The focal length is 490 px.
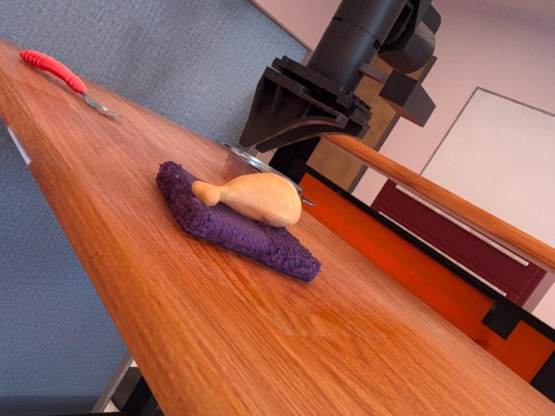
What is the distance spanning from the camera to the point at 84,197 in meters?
0.259

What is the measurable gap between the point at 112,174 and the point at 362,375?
199 mm

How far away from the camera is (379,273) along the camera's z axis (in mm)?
543

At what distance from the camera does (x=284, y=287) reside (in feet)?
0.998

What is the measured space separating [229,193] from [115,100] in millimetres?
379

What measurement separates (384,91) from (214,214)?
0.701ft

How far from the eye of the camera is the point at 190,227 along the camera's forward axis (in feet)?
0.945

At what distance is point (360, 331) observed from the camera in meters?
0.311

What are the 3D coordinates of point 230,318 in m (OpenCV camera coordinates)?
(-0.021, 0.049, 0.220)

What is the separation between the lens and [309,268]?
331 millimetres

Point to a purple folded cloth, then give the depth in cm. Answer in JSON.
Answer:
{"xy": [270, 252], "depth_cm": 31.7}

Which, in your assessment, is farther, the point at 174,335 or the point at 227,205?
the point at 227,205

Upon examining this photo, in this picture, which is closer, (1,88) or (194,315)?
(194,315)

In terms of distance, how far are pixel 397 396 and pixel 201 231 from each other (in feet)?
0.457

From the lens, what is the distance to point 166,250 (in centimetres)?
25.2

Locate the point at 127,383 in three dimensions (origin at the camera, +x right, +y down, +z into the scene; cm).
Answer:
(-35.1, 41.0, 114.9)

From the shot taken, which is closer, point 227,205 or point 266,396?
point 266,396

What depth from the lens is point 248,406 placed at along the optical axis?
164mm

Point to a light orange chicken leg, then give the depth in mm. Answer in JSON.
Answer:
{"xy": [275, 203], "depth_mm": 340}
